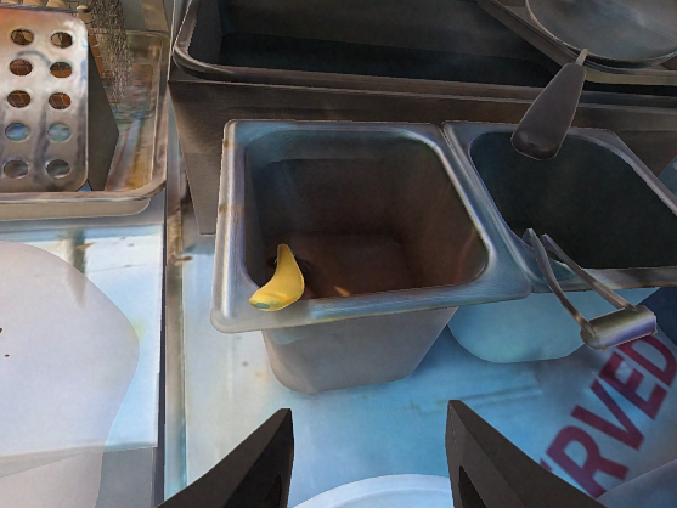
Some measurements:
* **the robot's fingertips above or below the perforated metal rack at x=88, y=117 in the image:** below
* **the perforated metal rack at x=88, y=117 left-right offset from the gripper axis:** 10.6in left
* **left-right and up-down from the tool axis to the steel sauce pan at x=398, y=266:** 1.0in right, then 1.9in down
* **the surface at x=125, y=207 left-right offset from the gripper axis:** 9.2in left
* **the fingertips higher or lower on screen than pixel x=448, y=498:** higher
